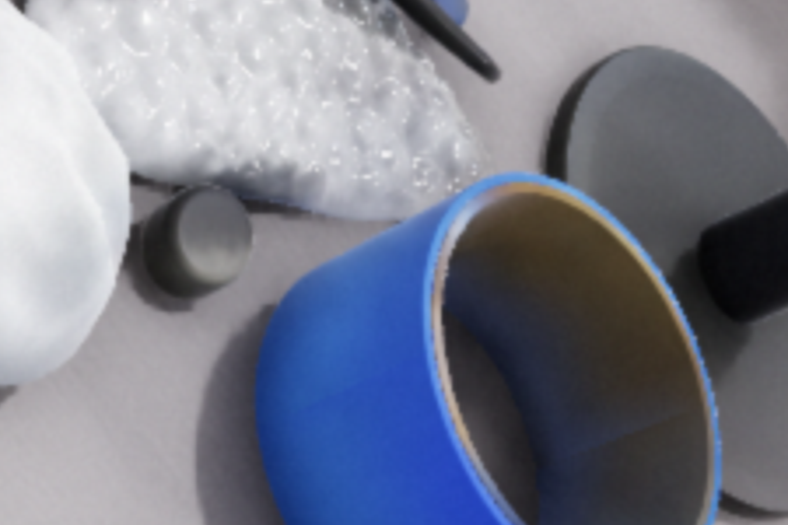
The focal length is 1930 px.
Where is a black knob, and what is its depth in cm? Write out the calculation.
Position in the image: (201, 243)
Edges: (171, 199), (223, 286)
Apparent size = sqrt((223 - 171)^2 + (286 - 199)^2) = 101 px
Actual size: about 1.7 cm
Depth = focal length * actual size / apparent size = 1930 * 1.7 / 101 = 32.5 cm
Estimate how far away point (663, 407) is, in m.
0.374
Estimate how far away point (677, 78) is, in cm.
46.6
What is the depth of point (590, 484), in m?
0.384
